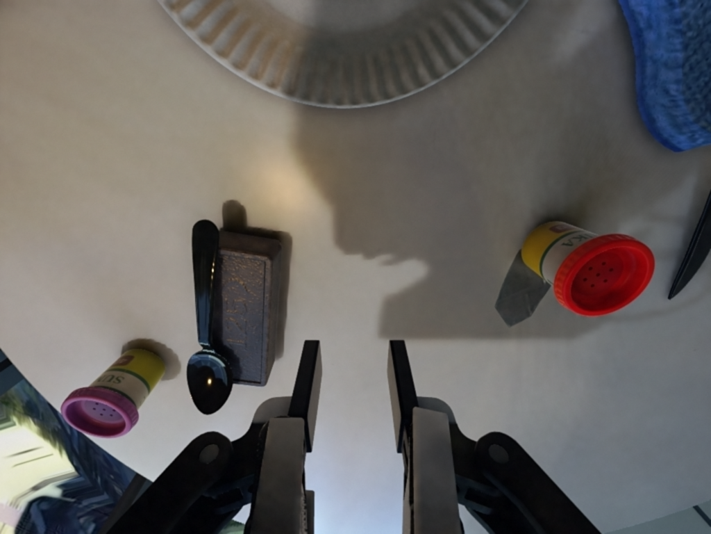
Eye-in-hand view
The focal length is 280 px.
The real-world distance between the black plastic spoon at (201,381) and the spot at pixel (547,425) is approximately 355 mm.
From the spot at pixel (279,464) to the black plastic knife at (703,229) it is 295 mm.
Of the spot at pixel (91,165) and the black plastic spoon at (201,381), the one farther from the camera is the black plastic spoon at (201,381).
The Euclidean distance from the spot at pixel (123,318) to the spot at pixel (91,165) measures 127 mm.
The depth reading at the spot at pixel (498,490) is 77 mm.
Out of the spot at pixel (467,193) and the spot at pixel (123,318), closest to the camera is the spot at pixel (467,193).
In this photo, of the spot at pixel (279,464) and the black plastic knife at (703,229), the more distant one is the black plastic knife at (703,229).
